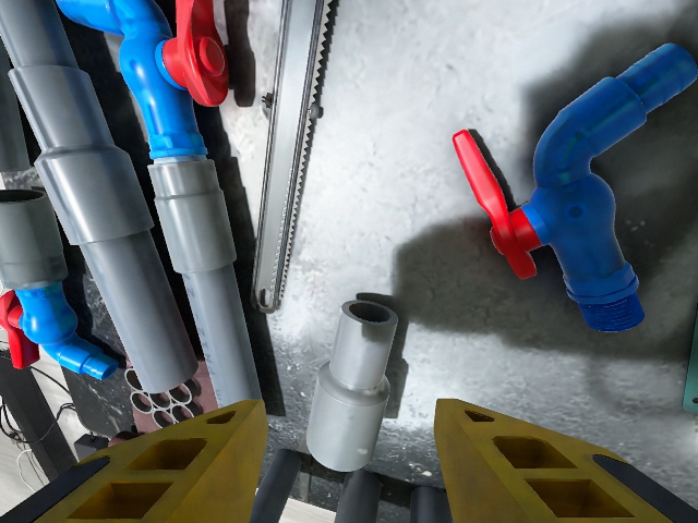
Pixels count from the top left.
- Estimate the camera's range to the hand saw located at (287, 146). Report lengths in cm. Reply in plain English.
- The picture puts the hand saw located at (287, 146) at a depth of 15.4 centimetres.
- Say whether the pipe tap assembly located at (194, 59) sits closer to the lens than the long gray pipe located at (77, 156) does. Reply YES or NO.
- YES
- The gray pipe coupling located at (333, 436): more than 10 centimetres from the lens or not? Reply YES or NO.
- YES
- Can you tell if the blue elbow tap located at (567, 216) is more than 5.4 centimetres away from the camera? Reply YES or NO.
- YES
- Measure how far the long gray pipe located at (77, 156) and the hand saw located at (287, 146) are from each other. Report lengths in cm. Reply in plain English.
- Going straight from the long gray pipe located at (77, 156) to the hand saw located at (287, 146) covers 9.9 centimetres.
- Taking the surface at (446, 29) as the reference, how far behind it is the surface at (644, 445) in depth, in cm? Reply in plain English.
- Relative to the camera, the surface at (644, 445) is deeper than the surface at (446, 29) by 4.3 centimetres.
